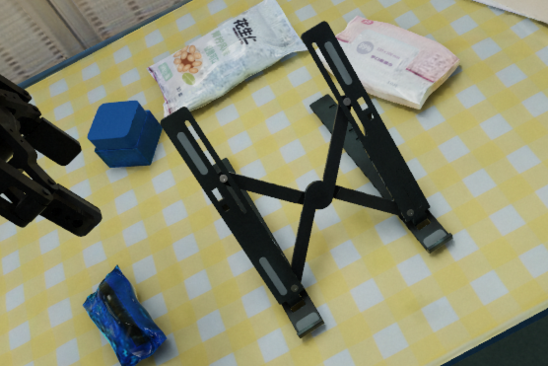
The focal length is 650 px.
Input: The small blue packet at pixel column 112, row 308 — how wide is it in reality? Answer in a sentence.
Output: The true width of the small blue packet at pixel column 112, row 308 is 2 inches.
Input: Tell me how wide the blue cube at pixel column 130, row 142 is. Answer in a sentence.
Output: The width across the blue cube at pixel column 130, row 142 works out to 3 inches.
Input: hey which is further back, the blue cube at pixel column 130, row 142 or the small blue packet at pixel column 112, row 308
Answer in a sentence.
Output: Seen from the camera, of the blue cube at pixel column 130, row 142 and the small blue packet at pixel column 112, row 308 the further one is the blue cube.
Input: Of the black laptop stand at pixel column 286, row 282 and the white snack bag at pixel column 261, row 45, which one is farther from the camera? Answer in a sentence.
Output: Between the white snack bag at pixel column 261, row 45 and the black laptop stand at pixel column 286, row 282, the greater distance from the camera belongs to the white snack bag.
